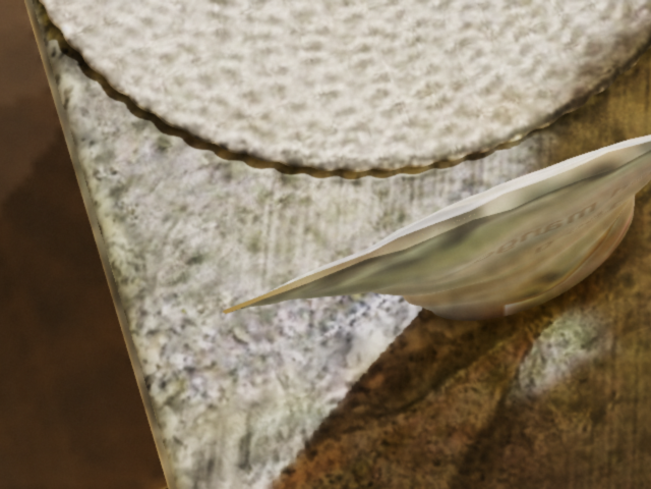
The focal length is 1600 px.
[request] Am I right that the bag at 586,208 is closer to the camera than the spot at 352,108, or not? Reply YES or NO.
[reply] YES
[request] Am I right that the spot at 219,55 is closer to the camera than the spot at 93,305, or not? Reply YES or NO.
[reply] YES
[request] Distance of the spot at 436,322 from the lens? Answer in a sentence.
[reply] By my estimate, the spot at 436,322 is 0.751 meters from the camera.
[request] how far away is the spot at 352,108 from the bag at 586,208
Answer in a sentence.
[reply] The actual distance between the bag at 586,208 and the spot at 352,108 is close to 0.202 meters.
